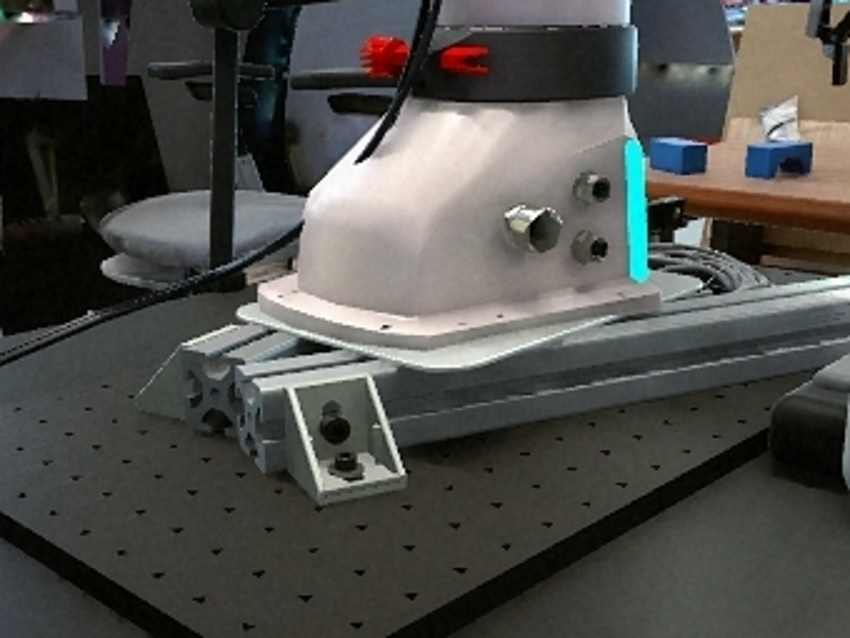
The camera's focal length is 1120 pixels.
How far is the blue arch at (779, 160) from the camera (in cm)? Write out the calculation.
Physical span ~ 6.6 cm
Edges: (745, 160), (811, 160)
Span in the image = 811 - 745 = 66 px
Distance = focal length * physical span / span in the image = 1120 * 6.6 / 66 = 112.0 cm
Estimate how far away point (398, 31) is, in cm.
210.6
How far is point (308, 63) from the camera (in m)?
2.244
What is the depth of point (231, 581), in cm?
39.3
